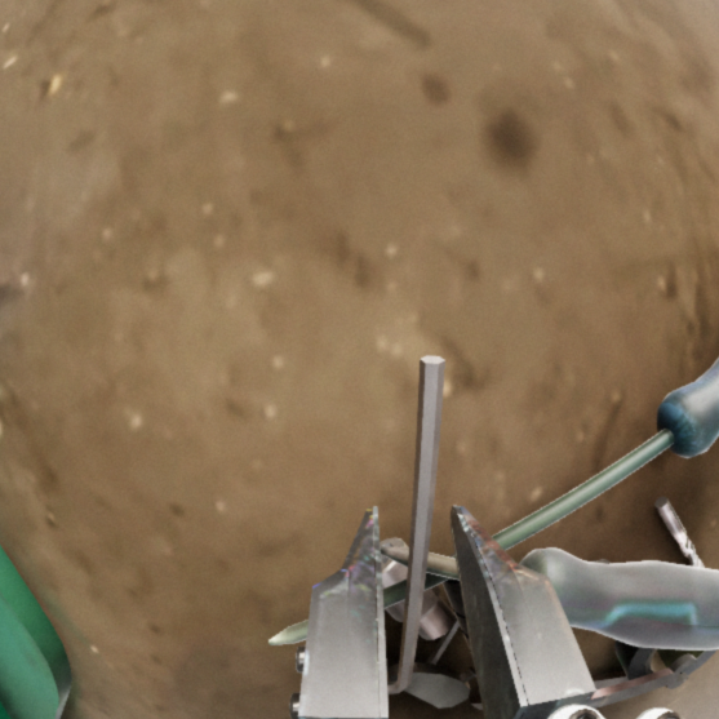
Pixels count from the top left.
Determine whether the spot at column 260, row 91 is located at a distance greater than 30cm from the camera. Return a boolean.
false

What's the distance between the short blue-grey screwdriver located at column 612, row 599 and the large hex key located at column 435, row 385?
About 8.8cm apart.

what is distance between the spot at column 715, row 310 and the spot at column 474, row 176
It comes to 10.8cm.

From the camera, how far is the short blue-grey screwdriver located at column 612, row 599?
The camera is 10.0cm from the short blue-grey screwdriver located at column 612, row 599.

